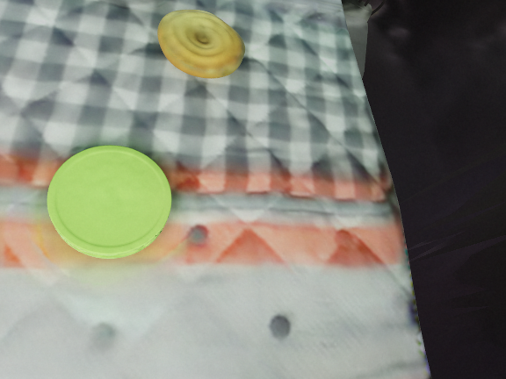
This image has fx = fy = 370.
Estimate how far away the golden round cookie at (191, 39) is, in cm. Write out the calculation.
True size ~ 4.3 cm
Edges: (159, 23), (240, 64)
Size in the image = sqrt((240 - 159)**2 + (64 - 23)**2) = 91 px
Depth = focal length * true size / size in the image = 370 * 4.3 / 91 = 17.5 cm
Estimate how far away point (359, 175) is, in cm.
18.0
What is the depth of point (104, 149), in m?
0.141
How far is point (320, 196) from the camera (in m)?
0.169
